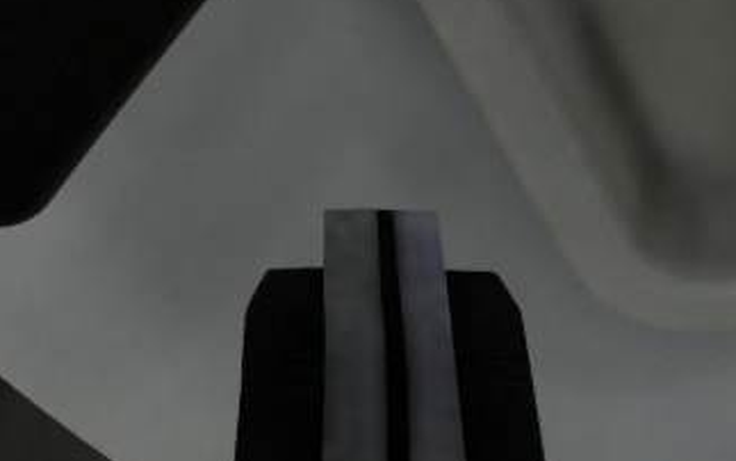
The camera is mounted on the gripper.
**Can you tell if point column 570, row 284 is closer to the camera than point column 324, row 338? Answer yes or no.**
no

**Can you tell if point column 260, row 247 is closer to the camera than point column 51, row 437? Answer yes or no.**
yes

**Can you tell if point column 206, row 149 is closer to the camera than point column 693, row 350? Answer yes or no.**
yes

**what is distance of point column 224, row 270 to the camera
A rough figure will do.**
11in

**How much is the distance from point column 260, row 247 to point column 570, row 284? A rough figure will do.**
3in

